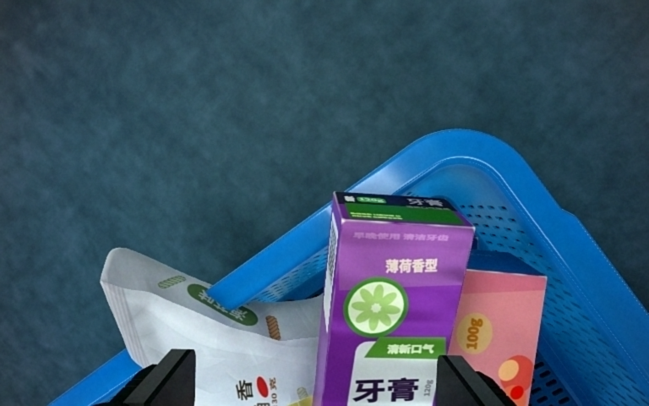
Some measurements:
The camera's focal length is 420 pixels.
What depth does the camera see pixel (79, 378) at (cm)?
38.7 cm.

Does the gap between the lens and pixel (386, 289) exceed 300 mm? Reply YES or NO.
NO.

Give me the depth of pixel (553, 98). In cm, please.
28.1 cm.

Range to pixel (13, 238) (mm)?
383 mm.

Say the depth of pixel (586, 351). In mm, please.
248 mm.

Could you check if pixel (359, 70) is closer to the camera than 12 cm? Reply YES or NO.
NO.

